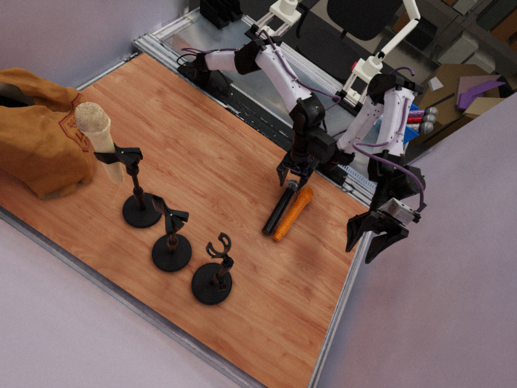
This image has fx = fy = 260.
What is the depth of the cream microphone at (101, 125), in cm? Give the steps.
True size ≈ 4.7 cm
Edges: (87, 136), (110, 119)
Apparent size = √((110 − 87)² + (136 − 119)²) = 29 px
Distance = focal length × true size ÷ apparent size = 260 × 4.7 ÷ 29 = 42.1 cm
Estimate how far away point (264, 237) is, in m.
0.856
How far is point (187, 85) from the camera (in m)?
1.027
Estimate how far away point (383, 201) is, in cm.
64.4
